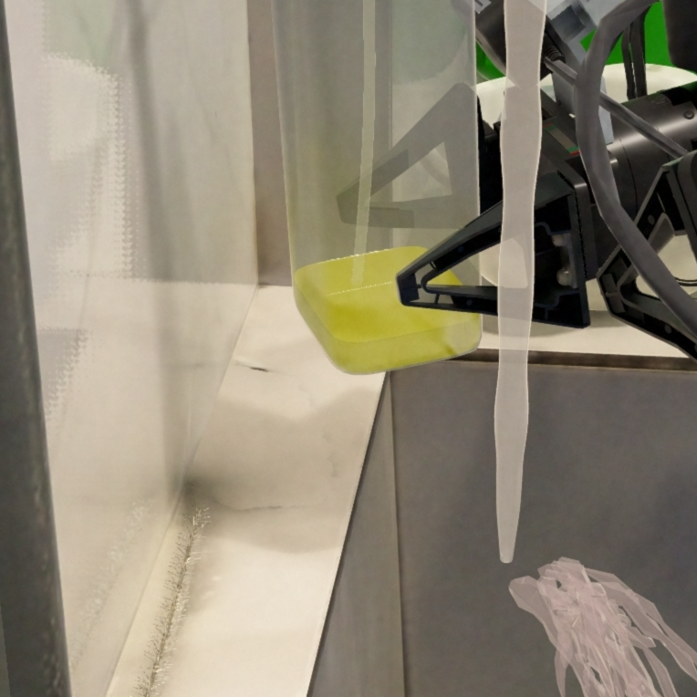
1. Please report the distance between the lens and the spot at (183, 232).
98.4 cm
2. For this image, determine the depth of the spot at (258, 528).
97.8 cm
3. The spot at (443, 389) is how far from the camera?
114.3 cm
4. Which sits further from the lens, the spot at (672, 582) or the spot at (538, 171)?
the spot at (672, 582)
5. Which is the more distant of the spot at (484, 616) and the spot at (8, 402)?
the spot at (484, 616)
